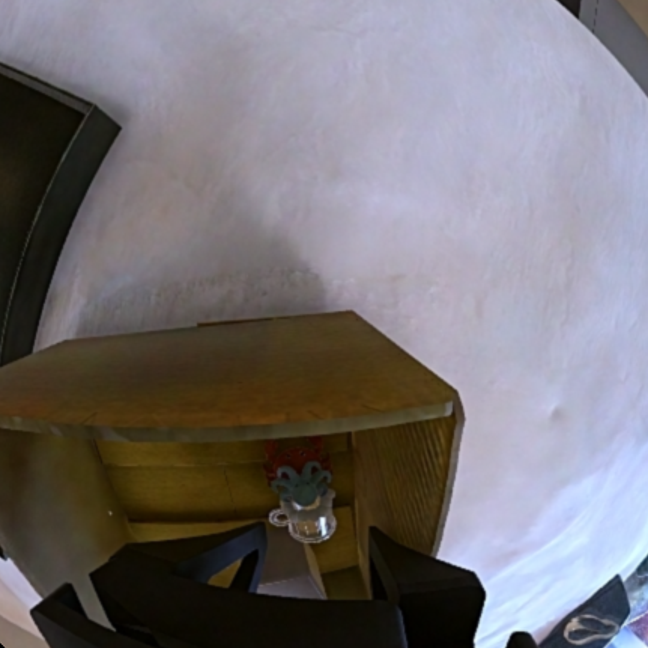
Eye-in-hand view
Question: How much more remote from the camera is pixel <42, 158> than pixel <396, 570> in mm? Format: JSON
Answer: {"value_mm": 57}

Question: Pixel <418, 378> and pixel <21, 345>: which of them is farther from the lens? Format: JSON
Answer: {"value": "pixel <21, 345>"}

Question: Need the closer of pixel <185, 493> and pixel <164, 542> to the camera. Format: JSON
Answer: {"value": "pixel <164, 542>"}

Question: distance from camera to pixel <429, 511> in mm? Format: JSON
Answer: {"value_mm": 84}

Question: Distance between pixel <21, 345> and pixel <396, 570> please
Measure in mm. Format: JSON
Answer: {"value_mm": 197}

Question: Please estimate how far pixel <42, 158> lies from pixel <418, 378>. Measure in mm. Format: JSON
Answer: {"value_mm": 209}

